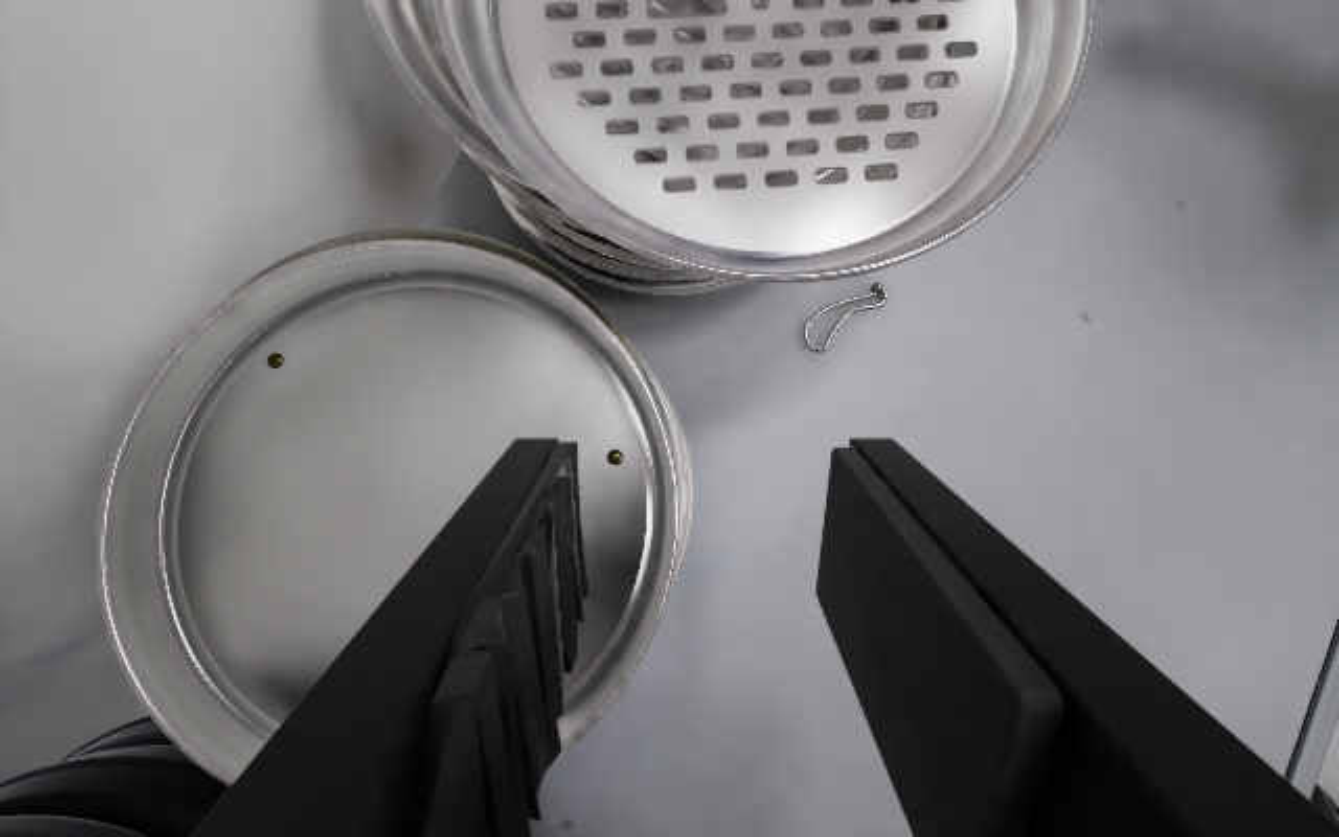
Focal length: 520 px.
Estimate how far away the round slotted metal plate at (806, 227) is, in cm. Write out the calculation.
Real span ≈ 12.8 cm
Edges: (493, 142), (1052, 142)
Span in the image = 1052 − 493 = 559 px
Distance = focal length × real span ÷ span in the image = 520 × 12.8 ÷ 559 = 11.9 cm
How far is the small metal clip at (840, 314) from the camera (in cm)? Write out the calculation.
Real span ≈ 4.0 cm
Edges: (805, 343), (880, 284)
Span in the image = √((880 − 805)² + (343 − 284)²) = 95 px
Distance = focal length × real span ÷ span in the image = 520 × 4.0 ÷ 95 = 21.9 cm
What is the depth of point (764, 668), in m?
0.208
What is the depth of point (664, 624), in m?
0.210
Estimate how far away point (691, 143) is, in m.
0.126
